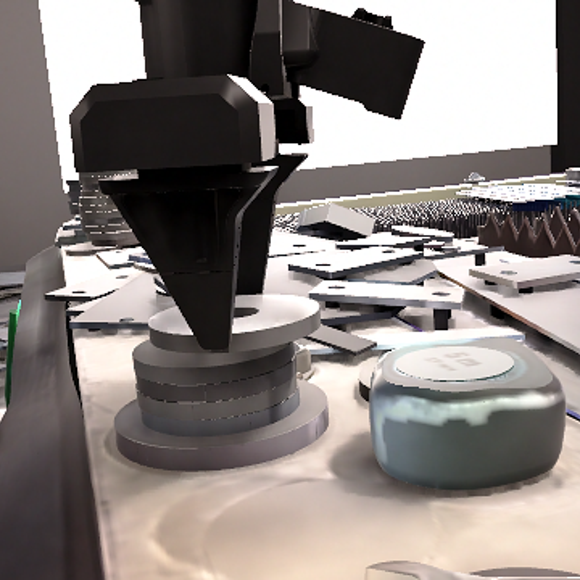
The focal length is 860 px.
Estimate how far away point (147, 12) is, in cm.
33.3
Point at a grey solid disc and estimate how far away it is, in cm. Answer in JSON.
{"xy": [297, 426], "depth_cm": 37.0}
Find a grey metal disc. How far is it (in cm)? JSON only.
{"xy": [198, 408], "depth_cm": 36.3}
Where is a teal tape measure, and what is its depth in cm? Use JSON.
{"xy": [439, 392], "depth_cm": 31.2}
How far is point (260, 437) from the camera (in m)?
0.361
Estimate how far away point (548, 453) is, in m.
0.321
